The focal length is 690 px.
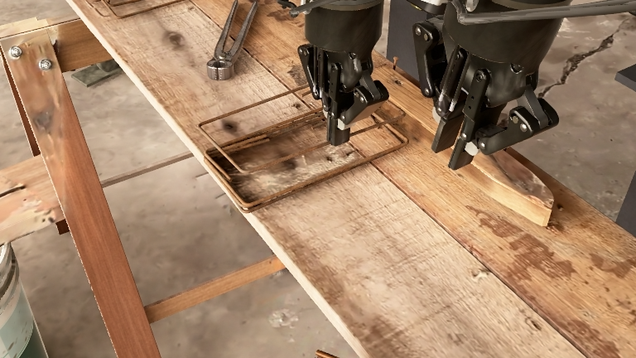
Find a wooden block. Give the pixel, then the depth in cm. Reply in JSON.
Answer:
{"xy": [527, 195], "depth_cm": 70.8}

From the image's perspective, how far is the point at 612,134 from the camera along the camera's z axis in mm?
2045

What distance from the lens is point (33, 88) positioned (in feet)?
3.772

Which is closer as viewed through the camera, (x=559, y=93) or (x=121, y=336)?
(x=121, y=336)

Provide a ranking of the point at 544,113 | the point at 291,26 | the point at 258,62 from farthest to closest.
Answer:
1. the point at 291,26
2. the point at 258,62
3. the point at 544,113

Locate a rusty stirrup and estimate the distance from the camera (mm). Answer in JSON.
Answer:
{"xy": [251, 106], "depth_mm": 796}

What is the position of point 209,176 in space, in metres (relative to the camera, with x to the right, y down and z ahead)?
(-0.303, -0.006, 1.940)

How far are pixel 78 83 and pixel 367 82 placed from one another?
1906 mm

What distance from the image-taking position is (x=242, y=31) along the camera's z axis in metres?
0.992

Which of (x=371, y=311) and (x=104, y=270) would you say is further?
(x=104, y=270)

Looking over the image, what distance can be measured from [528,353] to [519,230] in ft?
0.494

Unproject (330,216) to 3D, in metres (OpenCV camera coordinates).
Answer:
(0.012, 0.039, 0.717)

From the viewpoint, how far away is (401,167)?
77.8 centimetres

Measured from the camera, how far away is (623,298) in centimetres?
63.6

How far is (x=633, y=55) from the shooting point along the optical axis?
7.820ft

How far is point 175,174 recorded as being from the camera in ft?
6.408

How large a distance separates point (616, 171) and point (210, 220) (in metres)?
1.120

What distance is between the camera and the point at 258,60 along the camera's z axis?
95.6cm

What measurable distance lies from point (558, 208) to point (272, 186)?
0.305 m
